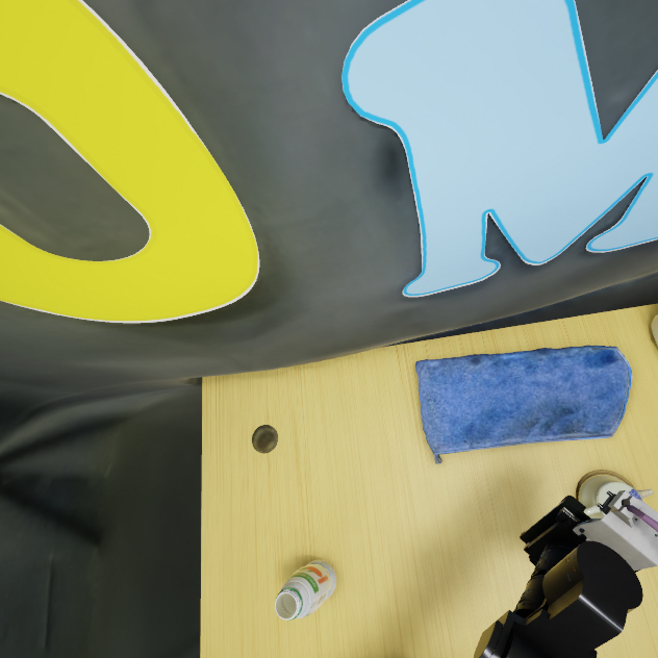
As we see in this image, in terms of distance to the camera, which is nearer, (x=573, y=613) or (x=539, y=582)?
(x=573, y=613)

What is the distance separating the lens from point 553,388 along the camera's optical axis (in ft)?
2.635

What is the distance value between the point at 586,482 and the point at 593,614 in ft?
1.467

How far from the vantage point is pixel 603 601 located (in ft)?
1.166

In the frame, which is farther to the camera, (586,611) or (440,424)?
(440,424)

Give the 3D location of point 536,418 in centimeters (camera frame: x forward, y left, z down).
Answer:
(80.2, -38.6, 16.5)

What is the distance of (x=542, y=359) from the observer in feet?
2.649

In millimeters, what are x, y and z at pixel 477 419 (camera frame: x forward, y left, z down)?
(811, -279, 169)

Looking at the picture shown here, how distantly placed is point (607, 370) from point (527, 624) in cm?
53.5

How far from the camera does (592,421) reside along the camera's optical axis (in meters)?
0.789

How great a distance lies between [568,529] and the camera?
479mm

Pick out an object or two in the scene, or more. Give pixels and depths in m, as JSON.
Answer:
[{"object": "folded blue towel", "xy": [459, 386], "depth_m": 0.829}]

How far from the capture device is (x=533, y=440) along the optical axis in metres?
0.793

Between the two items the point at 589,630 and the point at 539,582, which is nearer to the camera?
the point at 589,630

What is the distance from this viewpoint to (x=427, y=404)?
2.726ft

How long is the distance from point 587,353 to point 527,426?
0.559 ft

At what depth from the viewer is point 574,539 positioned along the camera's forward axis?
1.570 feet

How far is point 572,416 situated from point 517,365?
130 millimetres
